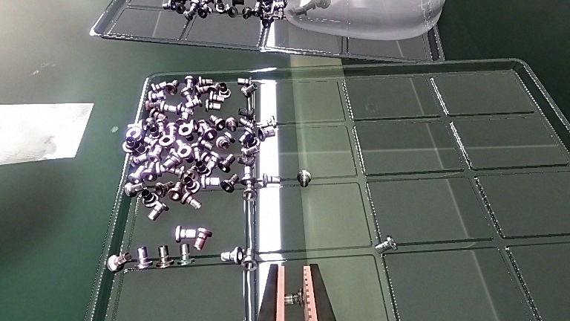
Measure how much further back the spot at (260, 6) is relative to the flanged metal fitting at (115, 262). Roughly is fine. Answer: Roughly 12 centimeters.
Measure how much further back the spot at (473, 2) is relative to the spot at (181, 62). Roughly is fine. Answer: Roughly 5 centimeters.
Measure how much further back the spot at (244, 63) is relative to the spot at (170, 169). Roughly is fine. Answer: Roughly 7 centimeters.
